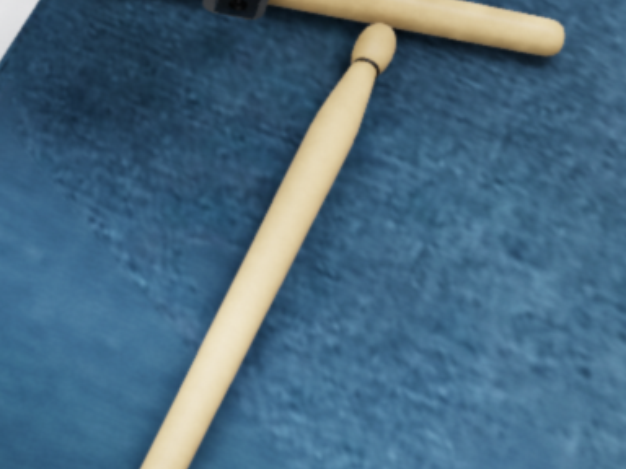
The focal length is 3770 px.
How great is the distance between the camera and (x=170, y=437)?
3.974ft

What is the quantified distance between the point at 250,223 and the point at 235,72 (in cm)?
6.7

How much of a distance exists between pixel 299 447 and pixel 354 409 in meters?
0.026

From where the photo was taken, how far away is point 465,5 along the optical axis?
1.352 metres

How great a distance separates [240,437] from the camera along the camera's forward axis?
123.4cm

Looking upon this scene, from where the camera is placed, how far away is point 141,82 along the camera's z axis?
131.6cm

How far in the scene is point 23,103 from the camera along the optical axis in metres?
1.299

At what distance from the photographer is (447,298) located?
1289mm

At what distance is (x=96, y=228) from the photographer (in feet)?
4.176

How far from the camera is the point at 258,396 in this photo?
1.246 meters

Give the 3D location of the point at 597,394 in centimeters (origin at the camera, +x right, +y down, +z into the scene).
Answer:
(9.7, 5.5, 127.8)

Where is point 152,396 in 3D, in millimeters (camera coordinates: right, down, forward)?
(-53, 53, 1236)

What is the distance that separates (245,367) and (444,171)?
4.67 inches

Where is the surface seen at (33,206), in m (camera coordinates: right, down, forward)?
(-0.094, -0.010, 1.273)

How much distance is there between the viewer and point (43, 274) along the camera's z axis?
1256 mm

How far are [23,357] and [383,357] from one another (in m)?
0.123
